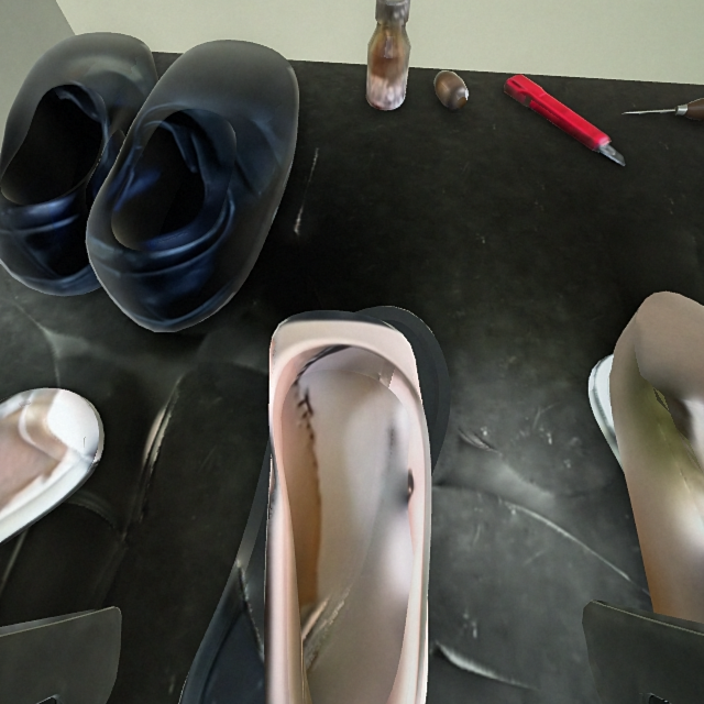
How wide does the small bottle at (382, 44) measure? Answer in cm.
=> 3.6 cm
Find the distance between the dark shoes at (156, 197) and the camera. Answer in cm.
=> 25.9 cm
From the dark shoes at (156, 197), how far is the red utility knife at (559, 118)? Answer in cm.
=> 34.5 cm
